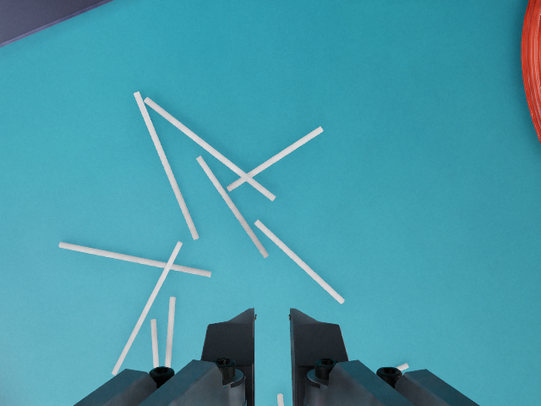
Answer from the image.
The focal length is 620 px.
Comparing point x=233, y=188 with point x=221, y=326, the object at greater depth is point x=233, y=188.
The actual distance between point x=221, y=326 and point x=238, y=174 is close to 0.075 m.
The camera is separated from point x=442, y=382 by 0.114 m.
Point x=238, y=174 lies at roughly 0.227 m from the camera.
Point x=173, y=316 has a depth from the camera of 0.236 m.
